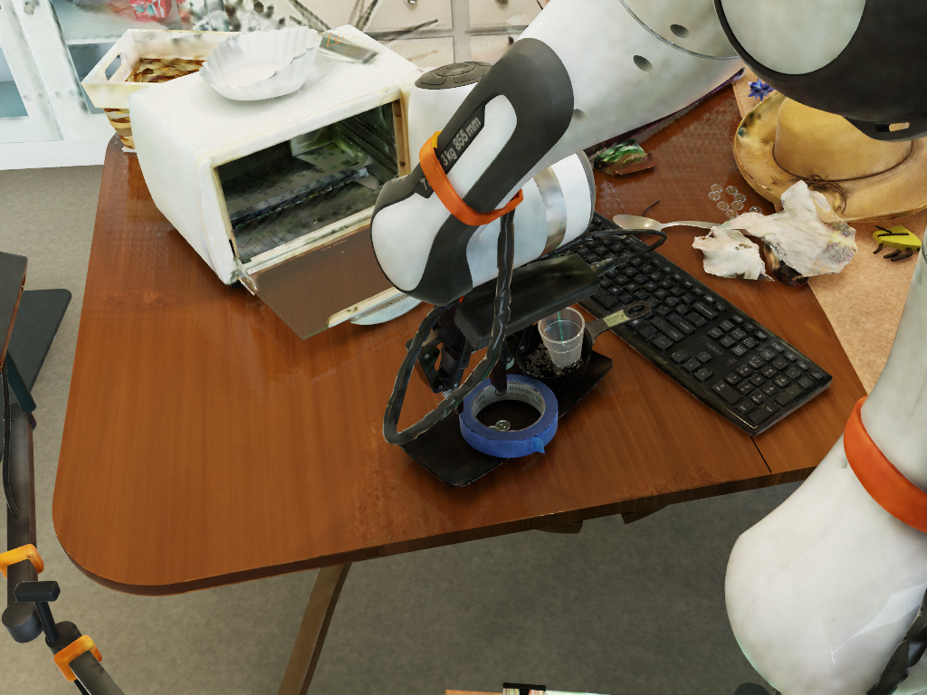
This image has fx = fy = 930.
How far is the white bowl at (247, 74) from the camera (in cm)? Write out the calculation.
Physical size ≈ 15.3 cm
Edges: (200, 72), (315, 57)
Apparent size = √((315 - 200)² + (72 - 57)²) = 116 px
Distance from the camera = focal length · physical size / apparent size = 930 · 15.3 / 116 = 122.7 cm
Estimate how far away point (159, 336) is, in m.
1.181
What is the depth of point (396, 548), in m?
0.947
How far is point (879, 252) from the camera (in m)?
1.254
